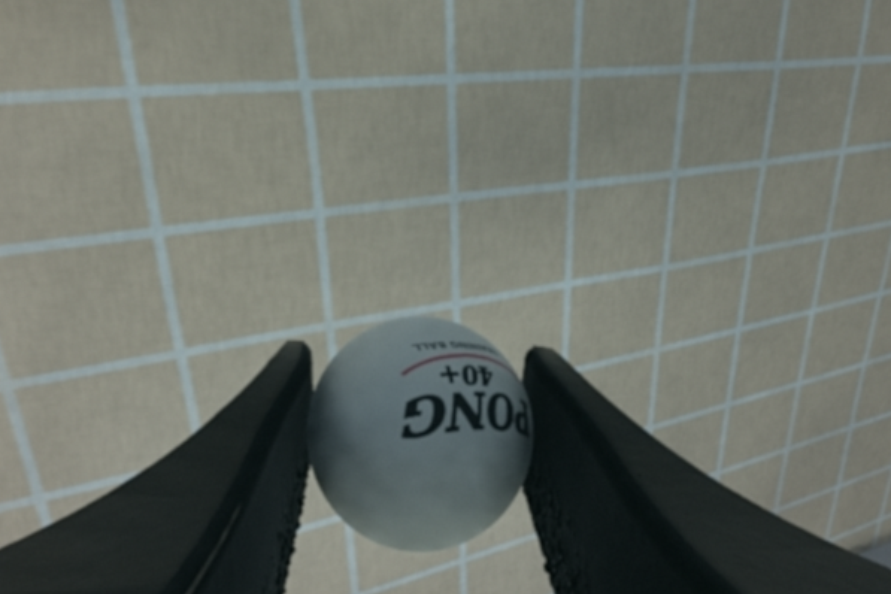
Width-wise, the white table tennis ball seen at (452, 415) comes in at 37 millimeters.
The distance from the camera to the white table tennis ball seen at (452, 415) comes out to 88 millimeters.
